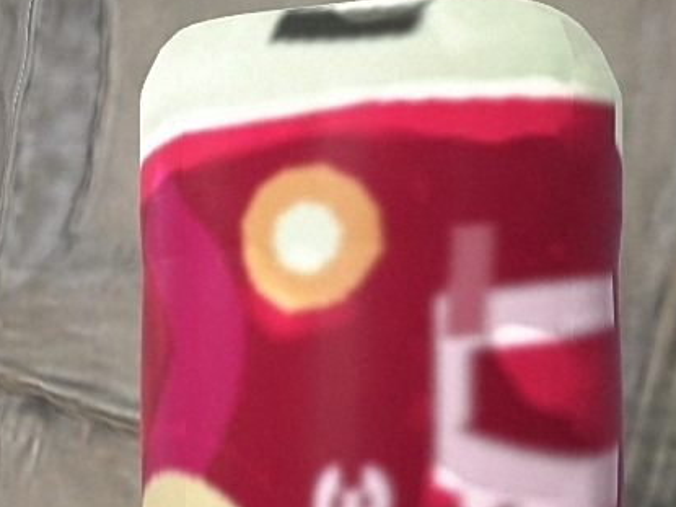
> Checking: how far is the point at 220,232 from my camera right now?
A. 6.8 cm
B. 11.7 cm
B
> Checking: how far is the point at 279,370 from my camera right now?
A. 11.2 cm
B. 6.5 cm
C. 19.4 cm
A
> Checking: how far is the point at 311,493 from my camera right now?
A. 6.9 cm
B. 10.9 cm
B
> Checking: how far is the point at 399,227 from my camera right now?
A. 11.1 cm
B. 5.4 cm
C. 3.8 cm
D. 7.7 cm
A
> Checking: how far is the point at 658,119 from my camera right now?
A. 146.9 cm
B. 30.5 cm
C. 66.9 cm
B
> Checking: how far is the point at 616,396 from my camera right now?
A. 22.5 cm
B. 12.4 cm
B
